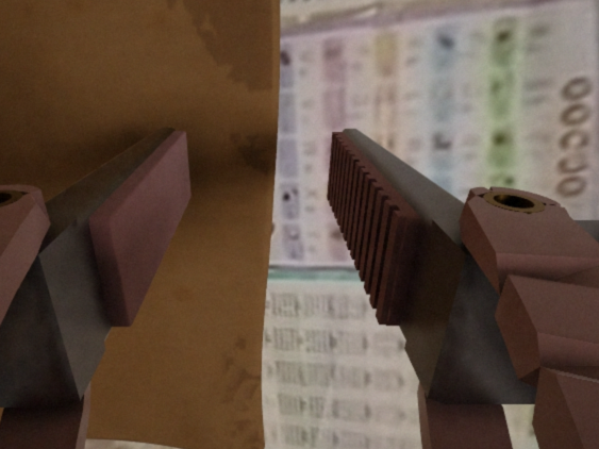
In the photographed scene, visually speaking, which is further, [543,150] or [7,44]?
[543,150]

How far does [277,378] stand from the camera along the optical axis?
660 millimetres

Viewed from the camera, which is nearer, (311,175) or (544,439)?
(544,439)

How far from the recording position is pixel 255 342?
0.158m

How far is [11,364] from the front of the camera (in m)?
0.042

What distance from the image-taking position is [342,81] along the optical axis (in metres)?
0.538

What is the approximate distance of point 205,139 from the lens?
0.125 metres

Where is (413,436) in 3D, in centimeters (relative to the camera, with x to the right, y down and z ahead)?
(18.4, 34.9, 64.6)

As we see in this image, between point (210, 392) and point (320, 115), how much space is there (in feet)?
1.513

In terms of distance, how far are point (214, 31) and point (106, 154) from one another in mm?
57

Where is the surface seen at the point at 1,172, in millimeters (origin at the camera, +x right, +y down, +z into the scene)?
(-112, -19, 132)

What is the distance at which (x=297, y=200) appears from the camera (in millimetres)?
585

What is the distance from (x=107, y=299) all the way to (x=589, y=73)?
0.619 meters

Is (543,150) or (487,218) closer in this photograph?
(487,218)

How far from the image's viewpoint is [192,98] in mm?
117

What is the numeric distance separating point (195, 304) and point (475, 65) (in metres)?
0.510

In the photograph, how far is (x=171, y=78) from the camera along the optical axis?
11.3cm

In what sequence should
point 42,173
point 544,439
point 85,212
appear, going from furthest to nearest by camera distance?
1. point 42,173
2. point 85,212
3. point 544,439

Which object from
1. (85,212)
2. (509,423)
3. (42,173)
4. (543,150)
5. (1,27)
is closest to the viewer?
(85,212)

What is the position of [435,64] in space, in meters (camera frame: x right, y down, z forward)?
(0.178, -0.213, 0.518)

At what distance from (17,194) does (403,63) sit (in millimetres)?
555

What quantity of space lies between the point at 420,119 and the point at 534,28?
0.165m

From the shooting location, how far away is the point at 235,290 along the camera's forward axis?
0.495 feet
